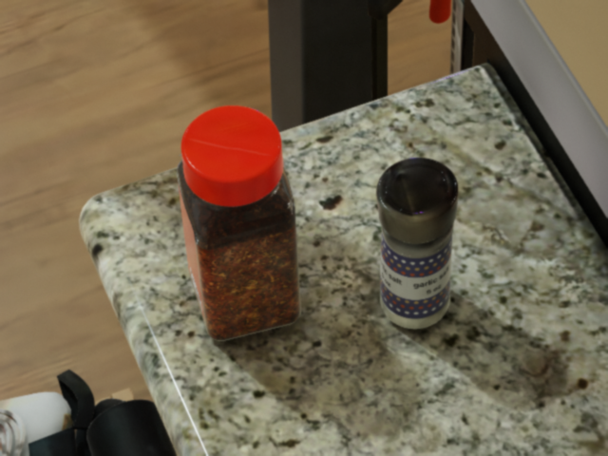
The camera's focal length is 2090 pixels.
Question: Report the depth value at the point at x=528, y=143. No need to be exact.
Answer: 1.3 m.

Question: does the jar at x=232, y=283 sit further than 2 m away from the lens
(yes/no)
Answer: No.

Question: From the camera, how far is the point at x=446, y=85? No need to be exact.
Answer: 1.4 m.

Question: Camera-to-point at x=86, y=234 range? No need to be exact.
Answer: 1.3 m.

